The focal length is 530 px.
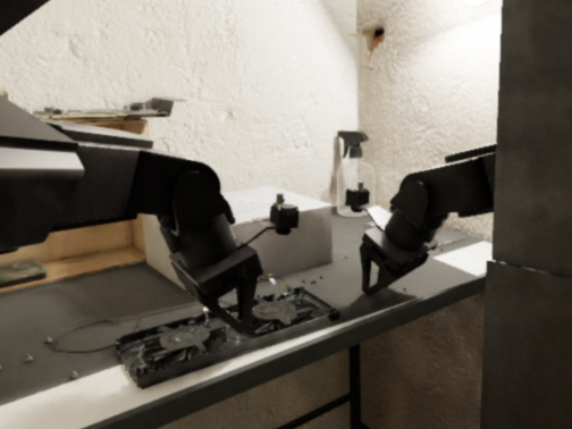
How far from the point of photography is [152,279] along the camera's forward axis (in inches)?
34.46

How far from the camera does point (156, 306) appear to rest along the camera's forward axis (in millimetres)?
774

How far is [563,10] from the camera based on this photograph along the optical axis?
0.28m

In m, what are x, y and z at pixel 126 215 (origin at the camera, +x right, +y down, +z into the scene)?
(-0.137, -0.001, 0.517)

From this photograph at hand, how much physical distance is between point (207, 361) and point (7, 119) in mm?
343

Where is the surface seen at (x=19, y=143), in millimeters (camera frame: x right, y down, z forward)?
(-148, -42, 341)

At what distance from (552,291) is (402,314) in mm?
398

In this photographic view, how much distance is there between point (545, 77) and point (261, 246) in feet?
1.86

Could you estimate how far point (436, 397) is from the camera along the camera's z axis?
45.98 inches

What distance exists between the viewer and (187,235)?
55.0 cm

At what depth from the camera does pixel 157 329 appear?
2.198ft

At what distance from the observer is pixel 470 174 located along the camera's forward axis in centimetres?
58.7

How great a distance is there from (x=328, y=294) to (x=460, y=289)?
0.20 meters

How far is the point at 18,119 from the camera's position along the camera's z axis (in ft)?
1.21
